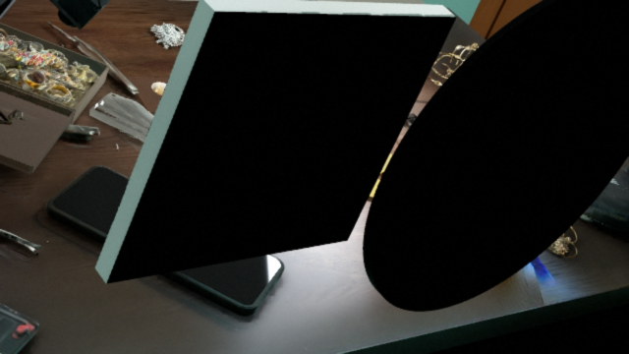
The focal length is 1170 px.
Is distance camera to the multicoloured bead bracelet near column 49, row 58 smaller than 200 centimetres?
1. Yes
2. No
1.
So how far away from us is the large steel tweezers near column 118, row 76 in this picture?
1. 103 centimetres
2. 54 centimetres
3. 29 centimetres
4. 194 centimetres
1.
What's the distance from my viewpoint to the surface at column 219, row 313?
1. 121 centimetres
2. 176 centimetres
3. 83 centimetres
4. 257 centimetres
3.
